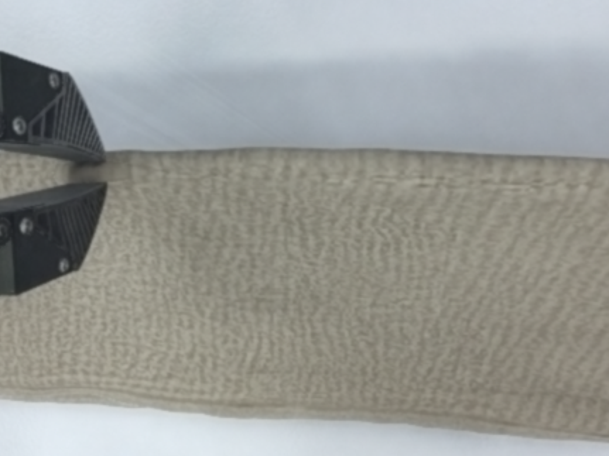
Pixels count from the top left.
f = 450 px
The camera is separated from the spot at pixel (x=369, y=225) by 21.7cm.
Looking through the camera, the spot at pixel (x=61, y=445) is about 29.1cm away.
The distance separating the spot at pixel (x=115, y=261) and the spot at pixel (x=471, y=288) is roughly 18.1cm.
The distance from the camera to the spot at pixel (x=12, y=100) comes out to 11.4cm.
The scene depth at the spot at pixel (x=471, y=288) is 22.8cm.
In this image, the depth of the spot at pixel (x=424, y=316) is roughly 23.9cm.
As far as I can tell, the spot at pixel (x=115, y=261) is 23.6cm from the camera.
